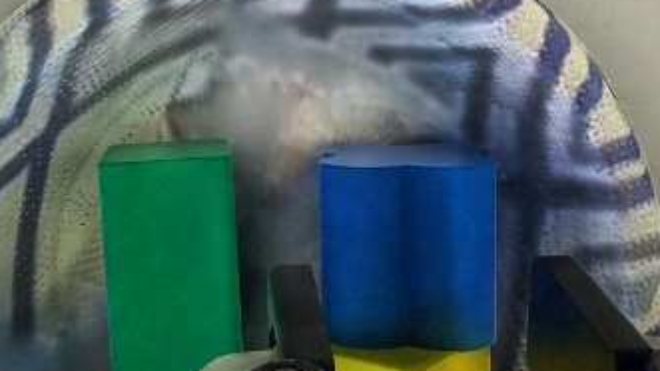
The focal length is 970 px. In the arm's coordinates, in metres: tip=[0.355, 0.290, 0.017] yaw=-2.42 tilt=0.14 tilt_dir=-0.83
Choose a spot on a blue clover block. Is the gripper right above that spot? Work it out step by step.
Blue clover block: at (429, 266)
Where the gripper would land: (396, 271)
Error right in the picture ~ 0.006 m
Error up in the picture ~ 0.001 m
Picture right, in the arm's axes = (cos(yaw), sin(yaw)) = (cos(-2.42), sin(-2.42)) = (-0.751, -0.661)
Picture up, in the arm's axes = (-sin(yaw), cos(yaw)) = (0.661, -0.751)
Move = error right * picture right + error up * picture up = 0.006 * (-0.751, -0.661) + 0.001 * (0.661, -0.751) = (-0.004, -0.005) m
Target = tip + move = (0.355, 0.290) + (-0.004, -0.005) = (0.351, 0.285) m
Length of the move = sqrt((-0.004)**2 + (-0.005)**2) = 0.006 m
Lined up (within 0.02 m)? 0.006 < 0.02, so yes
